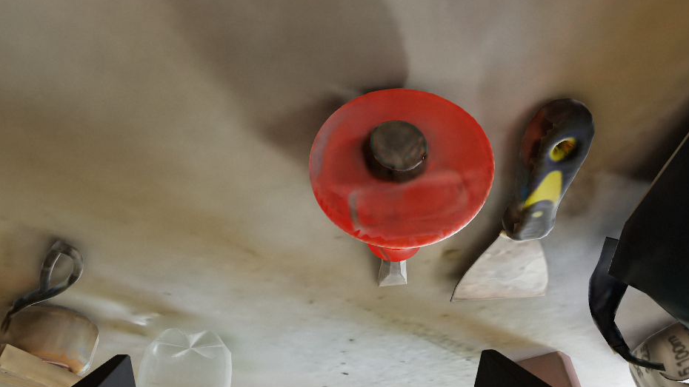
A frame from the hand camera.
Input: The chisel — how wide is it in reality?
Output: Approximately 7.6 cm
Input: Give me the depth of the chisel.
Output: Approximately 17.4 cm
